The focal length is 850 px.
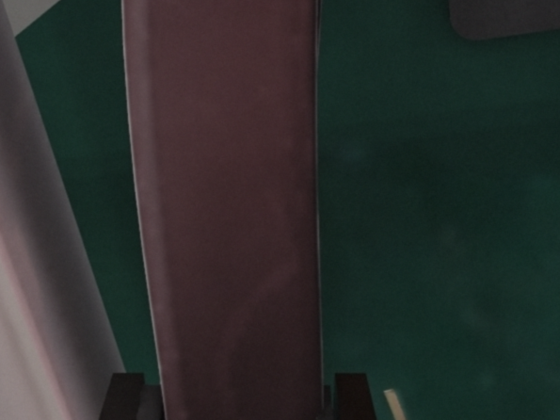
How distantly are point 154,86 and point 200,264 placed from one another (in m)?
0.02

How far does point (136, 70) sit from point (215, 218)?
18mm

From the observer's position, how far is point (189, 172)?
3.53 inches

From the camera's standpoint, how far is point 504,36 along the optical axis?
936 mm

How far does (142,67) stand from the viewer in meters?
0.09

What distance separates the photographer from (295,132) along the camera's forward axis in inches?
3.51

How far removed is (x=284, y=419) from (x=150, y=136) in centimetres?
3.9

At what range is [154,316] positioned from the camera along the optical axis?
0.10 metres

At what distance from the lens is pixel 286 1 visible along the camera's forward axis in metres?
0.09

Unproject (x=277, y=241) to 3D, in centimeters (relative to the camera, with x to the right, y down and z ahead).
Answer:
(0.0, 0.3, 9.3)

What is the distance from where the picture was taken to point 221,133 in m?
0.09

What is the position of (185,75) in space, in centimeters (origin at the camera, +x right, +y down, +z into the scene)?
(-1.0, -1.4, 8.7)

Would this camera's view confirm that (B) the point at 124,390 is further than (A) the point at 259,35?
Yes

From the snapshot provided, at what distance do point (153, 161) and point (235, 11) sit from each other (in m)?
0.02

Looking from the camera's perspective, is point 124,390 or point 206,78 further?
point 124,390

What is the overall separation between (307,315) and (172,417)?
0.82 inches

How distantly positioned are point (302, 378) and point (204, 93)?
0.120 ft

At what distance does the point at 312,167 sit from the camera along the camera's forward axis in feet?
0.30

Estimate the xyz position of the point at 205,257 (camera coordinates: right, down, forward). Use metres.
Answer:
(-0.008, 0.005, 0.093)

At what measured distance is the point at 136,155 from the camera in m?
0.09
